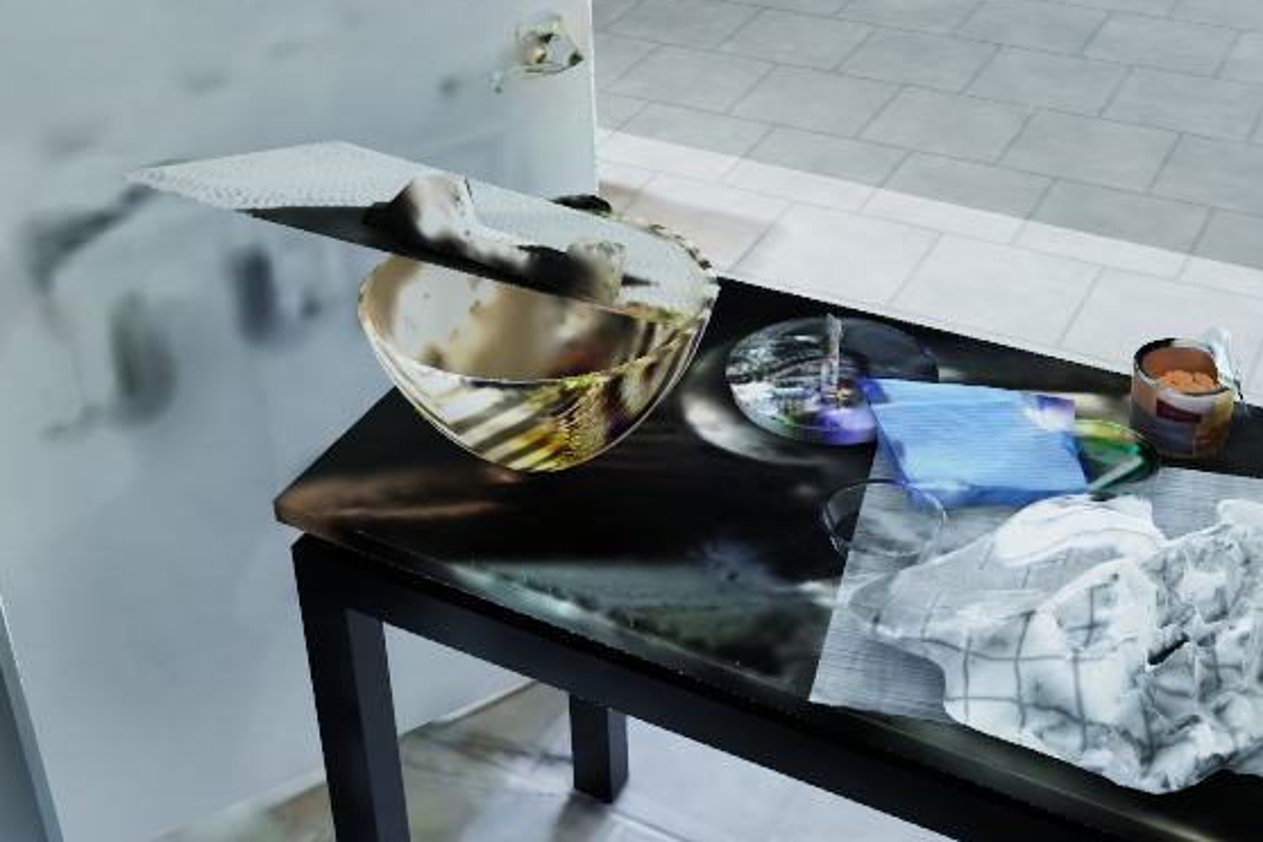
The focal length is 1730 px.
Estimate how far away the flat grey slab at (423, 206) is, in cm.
152.8
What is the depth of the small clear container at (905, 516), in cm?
134.7
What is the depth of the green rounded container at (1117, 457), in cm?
139.7
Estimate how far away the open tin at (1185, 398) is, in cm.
147.9
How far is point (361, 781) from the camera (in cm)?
155.9
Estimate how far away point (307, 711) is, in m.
2.104
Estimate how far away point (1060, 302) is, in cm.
306.1
